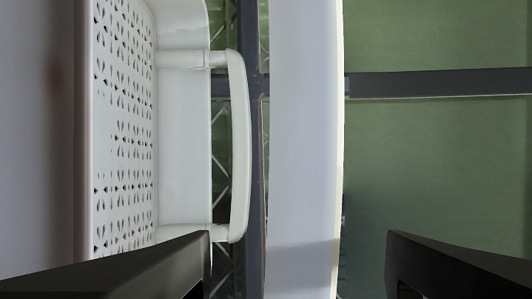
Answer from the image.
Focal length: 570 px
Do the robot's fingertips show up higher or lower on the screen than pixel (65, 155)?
Lower
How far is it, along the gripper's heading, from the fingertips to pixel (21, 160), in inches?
2 in
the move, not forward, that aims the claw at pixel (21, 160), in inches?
4 in to the left, then 0 in up
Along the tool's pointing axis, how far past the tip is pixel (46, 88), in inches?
3 in
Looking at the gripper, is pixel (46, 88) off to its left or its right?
Left
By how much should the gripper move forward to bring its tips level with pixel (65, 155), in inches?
2 in
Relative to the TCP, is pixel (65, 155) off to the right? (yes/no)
No
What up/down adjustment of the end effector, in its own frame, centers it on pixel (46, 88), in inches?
1 in up
